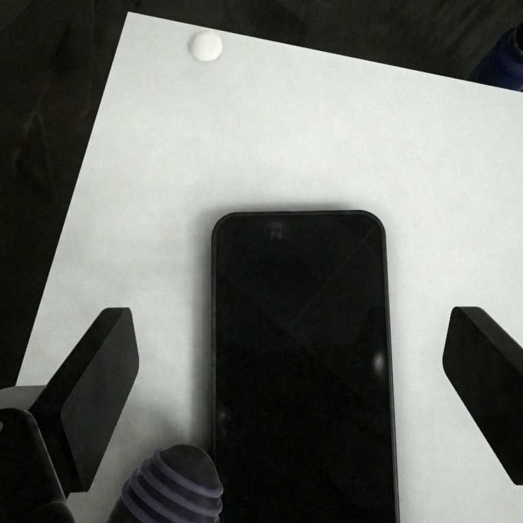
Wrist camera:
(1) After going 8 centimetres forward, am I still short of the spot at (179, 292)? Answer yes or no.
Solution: no
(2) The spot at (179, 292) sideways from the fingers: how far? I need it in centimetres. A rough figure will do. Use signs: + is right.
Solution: -4
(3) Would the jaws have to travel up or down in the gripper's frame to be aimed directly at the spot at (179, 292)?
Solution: down
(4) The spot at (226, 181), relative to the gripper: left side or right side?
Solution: left
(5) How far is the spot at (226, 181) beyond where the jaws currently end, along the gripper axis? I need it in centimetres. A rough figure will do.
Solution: 6
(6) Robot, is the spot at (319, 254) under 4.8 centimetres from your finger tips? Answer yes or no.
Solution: yes
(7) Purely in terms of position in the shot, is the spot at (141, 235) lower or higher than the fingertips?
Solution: higher
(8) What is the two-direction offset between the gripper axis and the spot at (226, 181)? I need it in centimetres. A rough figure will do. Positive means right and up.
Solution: (-2, 3)
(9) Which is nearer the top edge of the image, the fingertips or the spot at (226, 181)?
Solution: the spot at (226, 181)
